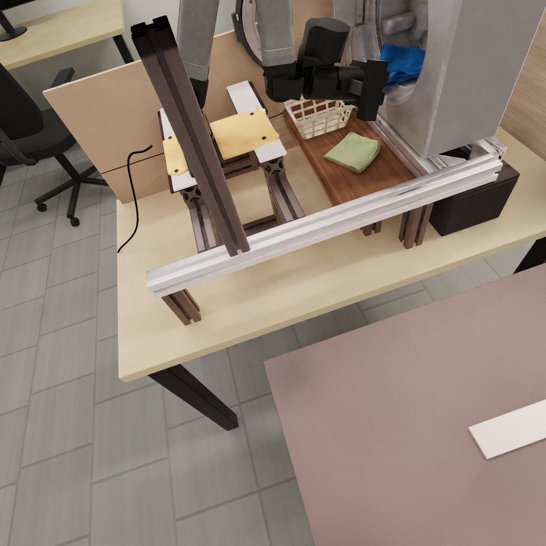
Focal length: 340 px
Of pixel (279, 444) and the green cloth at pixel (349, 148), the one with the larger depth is pixel (279, 444).
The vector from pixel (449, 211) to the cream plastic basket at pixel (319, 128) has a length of 369 mm.
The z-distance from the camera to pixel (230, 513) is 1163 mm.
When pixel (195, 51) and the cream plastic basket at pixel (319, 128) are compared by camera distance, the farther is the cream plastic basket at pixel (319, 128).
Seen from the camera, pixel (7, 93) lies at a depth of 1565 mm.
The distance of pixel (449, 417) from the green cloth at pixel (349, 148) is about 577 mm.
